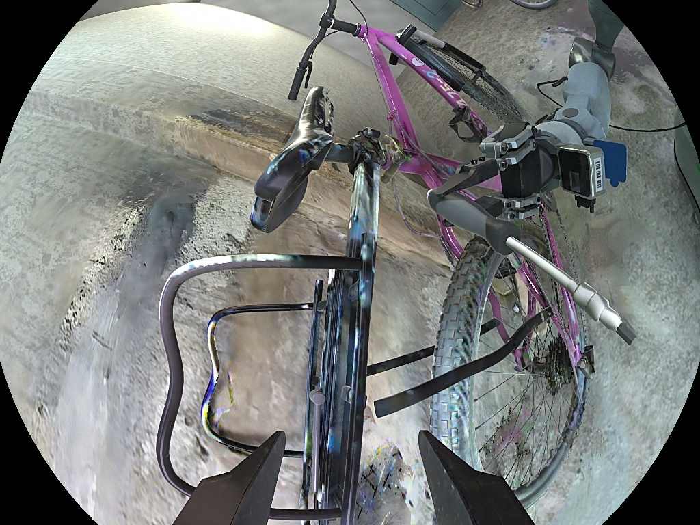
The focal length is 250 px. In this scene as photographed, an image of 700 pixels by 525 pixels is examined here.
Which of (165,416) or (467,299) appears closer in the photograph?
(165,416)

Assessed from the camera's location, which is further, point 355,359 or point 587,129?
point 587,129

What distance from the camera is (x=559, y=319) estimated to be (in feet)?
0.977

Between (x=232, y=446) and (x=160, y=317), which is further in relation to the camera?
(x=232, y=446)

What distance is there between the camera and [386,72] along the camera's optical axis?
431 millimetres

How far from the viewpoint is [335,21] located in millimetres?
468

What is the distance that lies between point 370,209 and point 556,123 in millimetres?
246

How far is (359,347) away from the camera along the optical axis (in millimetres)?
162

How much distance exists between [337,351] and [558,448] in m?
0.639

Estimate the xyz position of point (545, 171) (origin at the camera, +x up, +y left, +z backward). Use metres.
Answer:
(0.088, -0.188, -0.179)

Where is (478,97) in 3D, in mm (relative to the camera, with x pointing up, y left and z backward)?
(516, -403, -592)

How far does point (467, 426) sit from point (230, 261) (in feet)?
0.999

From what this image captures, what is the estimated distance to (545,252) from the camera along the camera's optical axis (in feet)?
1.520

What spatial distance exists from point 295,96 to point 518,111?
965mm

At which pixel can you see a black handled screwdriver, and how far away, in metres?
(586, 299), 0.064 metres

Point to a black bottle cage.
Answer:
(461, 113)

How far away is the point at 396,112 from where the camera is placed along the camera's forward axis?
0.375 m

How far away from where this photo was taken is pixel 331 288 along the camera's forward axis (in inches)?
10.02

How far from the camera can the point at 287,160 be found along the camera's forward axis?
0.204 m

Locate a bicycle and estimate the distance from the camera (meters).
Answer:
(452, 392), 0.244 meters
